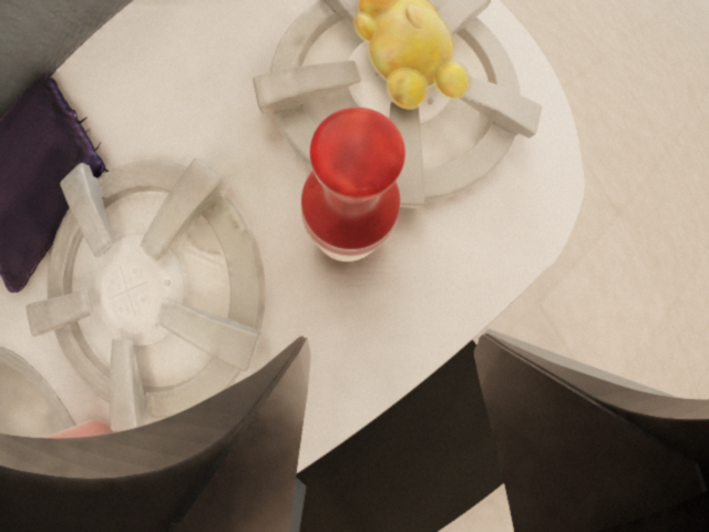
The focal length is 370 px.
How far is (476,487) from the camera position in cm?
66.7

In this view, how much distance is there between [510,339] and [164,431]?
60.8 cm

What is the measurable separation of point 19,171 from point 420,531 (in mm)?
899

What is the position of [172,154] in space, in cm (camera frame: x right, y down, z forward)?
(-9.5, -5.8, 16.8)

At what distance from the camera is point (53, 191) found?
157mm

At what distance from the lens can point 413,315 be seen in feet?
0.562

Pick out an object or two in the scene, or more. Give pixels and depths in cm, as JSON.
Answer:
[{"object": "red bottle", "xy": [361, 214], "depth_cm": 9.0}, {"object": "yellow toy", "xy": [421, 60], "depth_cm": 13.2}]

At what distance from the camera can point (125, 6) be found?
17.0 centimetres

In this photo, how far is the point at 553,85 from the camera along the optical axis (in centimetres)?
17.7

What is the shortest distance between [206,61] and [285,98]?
0.227ft

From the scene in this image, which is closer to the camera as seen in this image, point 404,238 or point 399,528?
point 404,238

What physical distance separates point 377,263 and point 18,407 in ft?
1.056

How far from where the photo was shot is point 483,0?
152 mm

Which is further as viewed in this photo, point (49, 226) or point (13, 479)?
point (49, 226)

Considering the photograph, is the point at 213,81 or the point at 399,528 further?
the point at 399,528

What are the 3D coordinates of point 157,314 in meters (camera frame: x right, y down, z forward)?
(-0.088, 0.022, 0.146)

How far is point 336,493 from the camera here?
0.656m

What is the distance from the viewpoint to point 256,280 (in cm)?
15.9
